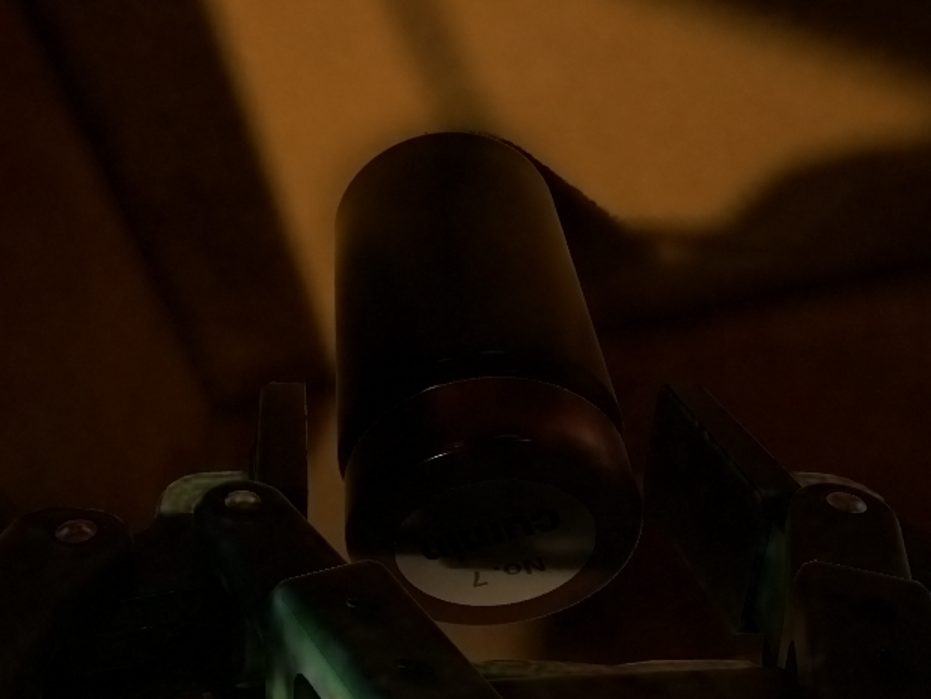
Question: Tool tip moves 0.03 metres along its heading. Still short of the surface at (658, 249) afterwards?
(A) Yes
(B) No
Answer: (A) Yes

Question: How far laterally do the gripper fingers have to travel to be aligned with the surface at (658, 249)?
(A) 0.053 metres right
(B) 0.053 metres left
Answer: (A) 0.053 metres right

Question: To point the jaws dead-on at the surface at (120, 470), how much should they move horizontally and vertically in the gripper's frame?
(A) 0.062 metres left, 0.017 metres down
(B) 0.062 metres right, 0.017 metres down
Answer: (A) 0.062 metres left, 0.017 metres down

Question: Is it an upward or downward move in the gripper's image to point at the surface at (658, 249)?
(A) down
(B) up
Answer: (B) up

Question: So how far away from us is the surface at (120, 470) in this picture?
(A) 0.480 metres
(B) 0.757 metres
(C) 0.304 metres
(D) 0.192 metres
Answer: (D) 0.192 metres

